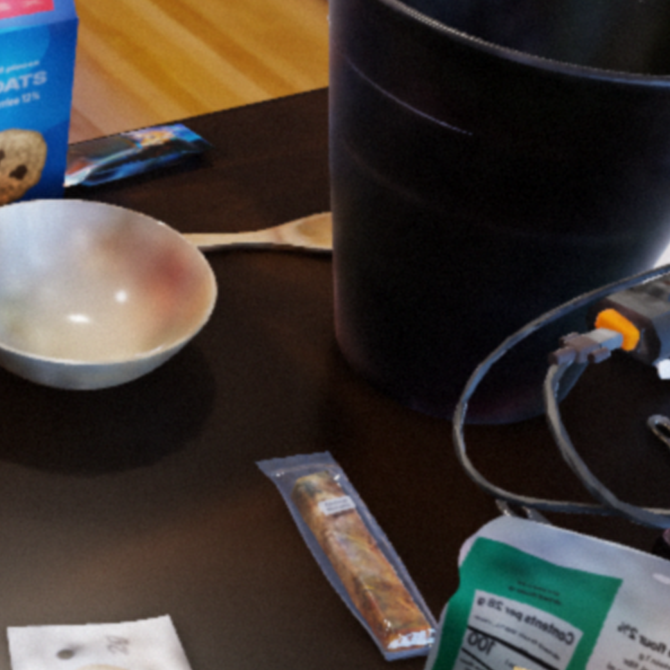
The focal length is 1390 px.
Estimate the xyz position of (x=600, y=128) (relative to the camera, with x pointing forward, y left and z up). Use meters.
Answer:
(0.707, -0.133, 0.102)

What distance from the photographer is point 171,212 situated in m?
1.016

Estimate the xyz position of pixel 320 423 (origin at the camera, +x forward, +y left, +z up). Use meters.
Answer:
(0.859, 0.009, -0.055)

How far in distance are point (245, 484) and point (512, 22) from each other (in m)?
0.361

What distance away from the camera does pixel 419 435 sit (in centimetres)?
86.6

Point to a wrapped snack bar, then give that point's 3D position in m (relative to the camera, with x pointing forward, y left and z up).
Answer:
(347, 537), at (0.752, -0.007, -0.111)

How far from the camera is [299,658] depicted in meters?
0.706

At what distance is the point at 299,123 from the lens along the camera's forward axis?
1.155 metres

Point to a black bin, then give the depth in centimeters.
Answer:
(475, 61), 69.4 centimeters

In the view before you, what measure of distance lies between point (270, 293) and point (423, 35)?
0.296 meters

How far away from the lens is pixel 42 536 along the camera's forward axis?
74.3cm

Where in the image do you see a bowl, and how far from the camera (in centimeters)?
[83, 318], 88.8 centimeters

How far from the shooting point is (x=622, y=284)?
639mm

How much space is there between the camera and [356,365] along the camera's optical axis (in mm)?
899

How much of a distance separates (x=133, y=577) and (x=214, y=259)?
0.308 m

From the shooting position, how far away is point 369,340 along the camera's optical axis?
34.28 inches
